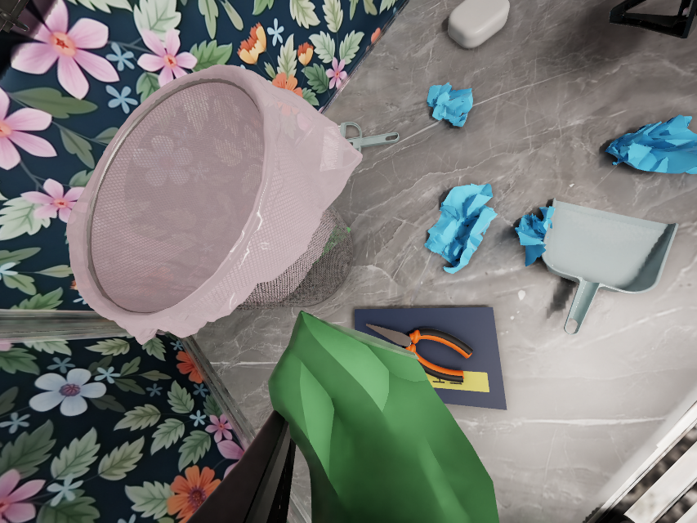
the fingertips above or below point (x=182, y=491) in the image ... above
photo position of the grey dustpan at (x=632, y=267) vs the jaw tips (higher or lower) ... higher
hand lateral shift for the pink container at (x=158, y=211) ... left: 26.0 cm
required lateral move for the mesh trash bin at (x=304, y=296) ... left
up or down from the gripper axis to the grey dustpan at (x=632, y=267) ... down
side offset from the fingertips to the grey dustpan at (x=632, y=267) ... right: 37.5 cm
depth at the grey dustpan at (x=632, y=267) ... 32.1 cm
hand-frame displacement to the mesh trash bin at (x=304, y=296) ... left: 5.8 cm, down: 10.1 cm, forward: 25.4 cm
